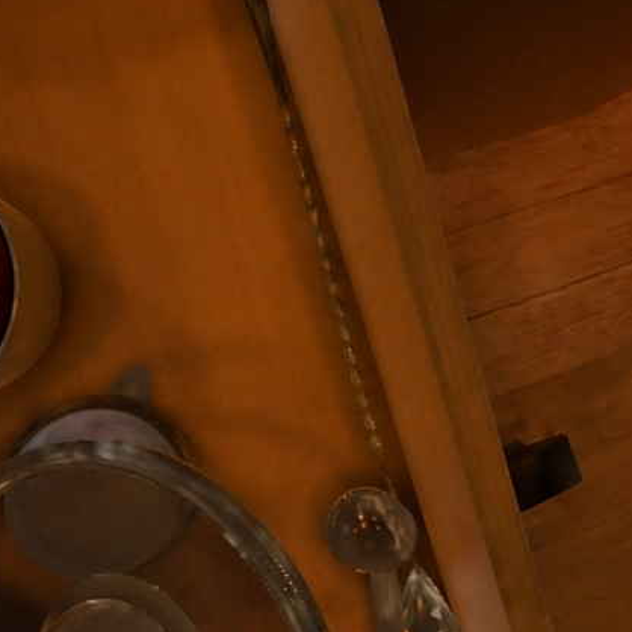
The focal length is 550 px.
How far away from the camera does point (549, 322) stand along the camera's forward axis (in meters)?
0.890

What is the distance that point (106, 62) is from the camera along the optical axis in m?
0.222

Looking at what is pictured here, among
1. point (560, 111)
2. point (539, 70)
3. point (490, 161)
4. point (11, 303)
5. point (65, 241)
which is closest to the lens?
point (11, 303)

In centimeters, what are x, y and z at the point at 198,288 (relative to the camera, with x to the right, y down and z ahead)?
(-4.8, -1.0, 22.9)

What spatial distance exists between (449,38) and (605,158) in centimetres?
72.9

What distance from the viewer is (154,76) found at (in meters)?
0.225

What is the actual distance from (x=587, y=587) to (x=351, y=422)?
0.921 meters

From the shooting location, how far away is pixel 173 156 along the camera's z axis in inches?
8.91

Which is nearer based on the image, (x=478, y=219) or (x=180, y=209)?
(x=180, y=209)

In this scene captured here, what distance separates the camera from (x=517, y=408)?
0.889 metres

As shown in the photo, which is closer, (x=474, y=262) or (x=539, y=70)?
(x=539, y=70)

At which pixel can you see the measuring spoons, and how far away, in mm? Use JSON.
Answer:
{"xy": [357, 520], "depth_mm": 240}

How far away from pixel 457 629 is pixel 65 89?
27.6 cm

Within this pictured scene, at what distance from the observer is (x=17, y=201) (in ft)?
0.722

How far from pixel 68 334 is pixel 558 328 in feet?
2.729

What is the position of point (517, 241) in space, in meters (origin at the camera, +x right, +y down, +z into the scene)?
(0.320, -0.115, 0.879)

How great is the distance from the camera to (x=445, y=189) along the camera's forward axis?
2.828 feet

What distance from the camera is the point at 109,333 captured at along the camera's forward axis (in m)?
0.226
